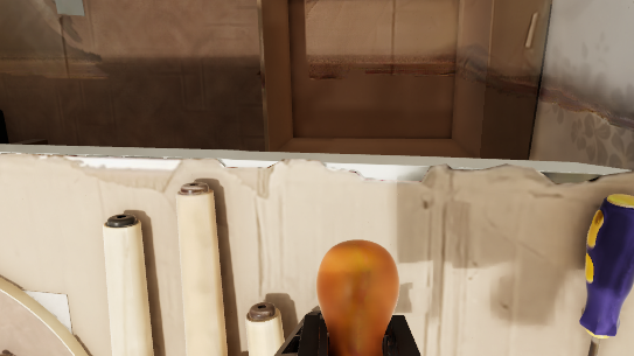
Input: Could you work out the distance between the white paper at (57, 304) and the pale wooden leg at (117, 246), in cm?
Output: Approximately 9.6 cm.
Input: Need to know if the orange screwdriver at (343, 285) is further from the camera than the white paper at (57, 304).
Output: No.
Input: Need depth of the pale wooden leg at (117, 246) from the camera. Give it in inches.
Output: Approximately 11.7 in.
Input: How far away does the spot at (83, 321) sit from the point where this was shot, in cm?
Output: Approximately 34.7 cm.
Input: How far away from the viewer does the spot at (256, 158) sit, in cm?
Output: Approximately 30.3 cm.
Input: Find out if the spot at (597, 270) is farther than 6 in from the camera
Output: Yes.
